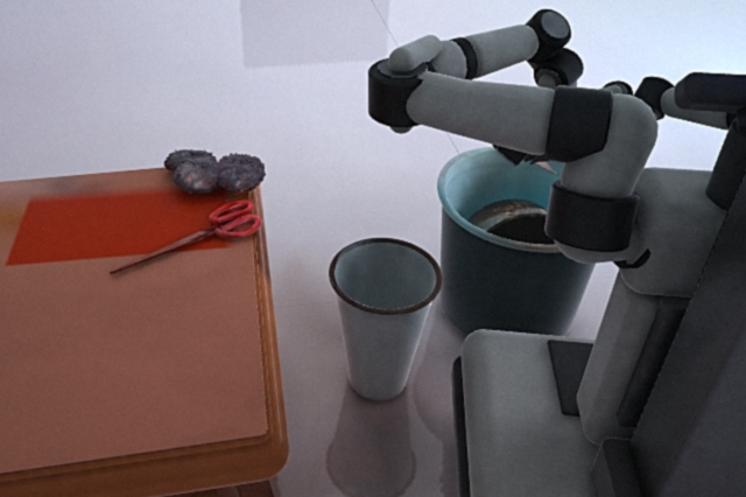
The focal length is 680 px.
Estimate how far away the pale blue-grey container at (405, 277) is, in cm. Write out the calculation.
Real span ~ 27.9 cm
Opposite edges: (348, 375), (399, 239)
Apparent span = sqrt((399 - 348)**2 + (375 - 239)**2) = 145 px
Distance = focal length * real span / apparent span = 680 * 27.9 / 145 = 130.8 cm
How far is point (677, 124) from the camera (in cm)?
219.4
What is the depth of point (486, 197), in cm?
152.9
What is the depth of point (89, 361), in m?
0.813
